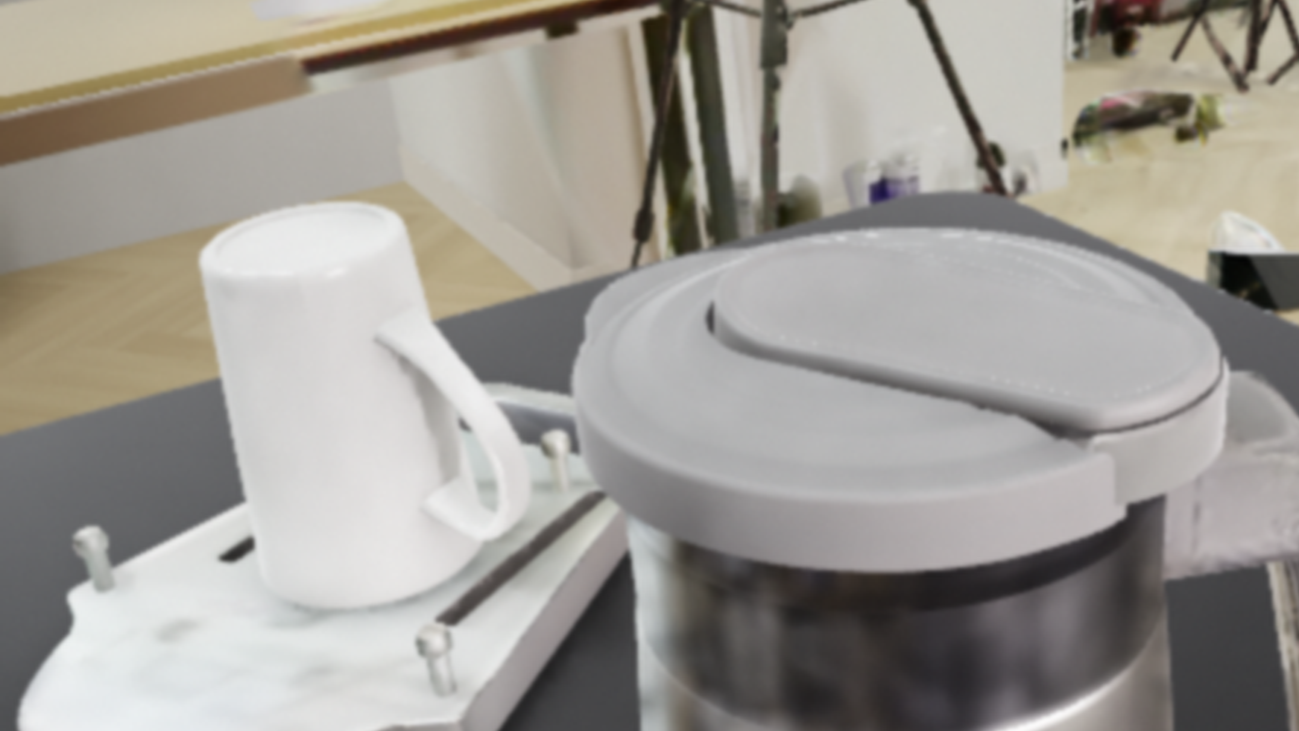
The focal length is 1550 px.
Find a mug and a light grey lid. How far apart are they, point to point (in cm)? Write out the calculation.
Mug: at (384, 516), depth ≈ 54.4 cm
Light grey lid: at (694, 361), depth ≈ 20.6 cm
Difference in the image plane ≈ 12.6 cm
Depth difference = 54.4 − 20.6 = 33.8 cm
Total distance = √(difference in the image plane² + depth difference²) = √(12.6² + 33.8²) = 36.1 cm
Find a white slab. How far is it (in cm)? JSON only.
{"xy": [235, 723], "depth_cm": 50.4}
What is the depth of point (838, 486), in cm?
18.0
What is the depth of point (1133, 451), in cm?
18.3
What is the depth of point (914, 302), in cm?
21.3
